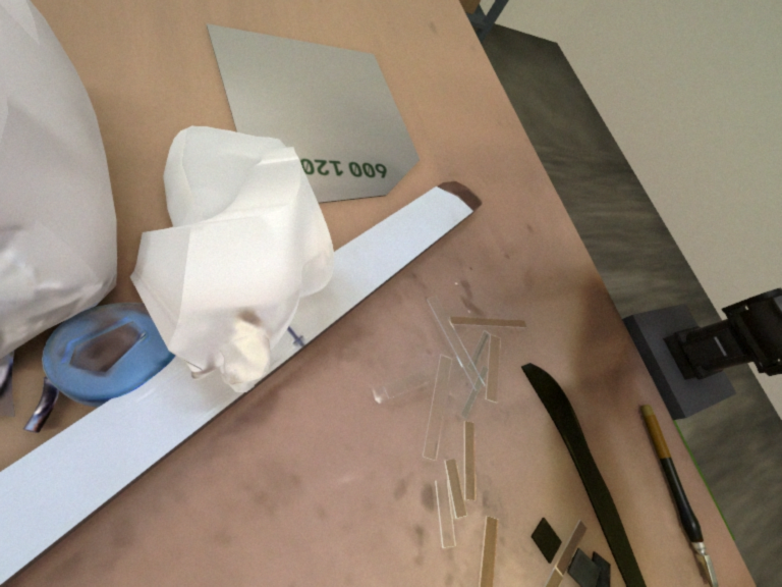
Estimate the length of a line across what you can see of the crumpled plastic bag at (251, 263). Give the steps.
Real size: about 12.2 cm
Endpoints: (150, 231), (323, 287)
Size in the image = sqrt((323 - 150)^2 + (287 - 231)^2) = 182 px
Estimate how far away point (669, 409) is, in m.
0.514
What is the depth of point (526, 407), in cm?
40.1
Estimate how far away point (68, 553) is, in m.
0.226
